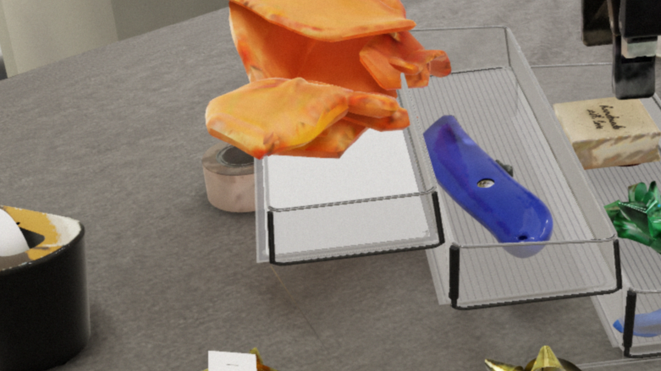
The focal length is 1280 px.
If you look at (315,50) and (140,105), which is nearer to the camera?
(315,50)

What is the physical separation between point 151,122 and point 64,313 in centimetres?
27.2

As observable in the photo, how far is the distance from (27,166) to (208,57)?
18.6 cm

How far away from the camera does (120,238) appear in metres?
0.727

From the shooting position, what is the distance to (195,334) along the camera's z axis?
637 mm

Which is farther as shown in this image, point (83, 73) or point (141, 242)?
point (83, 73)

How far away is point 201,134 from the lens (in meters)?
0.835

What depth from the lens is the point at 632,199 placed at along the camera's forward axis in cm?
64.7

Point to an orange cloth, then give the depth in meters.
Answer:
(296, 30), 0.639 meters

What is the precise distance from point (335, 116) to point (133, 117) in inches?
11.93

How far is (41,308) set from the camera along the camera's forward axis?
1.958 ft

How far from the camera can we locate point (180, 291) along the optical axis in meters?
0.672

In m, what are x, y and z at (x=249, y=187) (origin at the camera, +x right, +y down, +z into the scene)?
(-0.046, 0.001, 0.730)

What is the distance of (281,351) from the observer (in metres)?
0.618

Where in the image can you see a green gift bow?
[651, 220]

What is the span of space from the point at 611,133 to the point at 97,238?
0.968ft

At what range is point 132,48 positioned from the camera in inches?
38.66

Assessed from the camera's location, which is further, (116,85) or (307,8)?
(116,85)

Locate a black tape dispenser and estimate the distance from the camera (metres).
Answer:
(12,330), 0.601 metres

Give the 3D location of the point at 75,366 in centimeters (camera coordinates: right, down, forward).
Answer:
(-12.4, 8.8, 62.3)
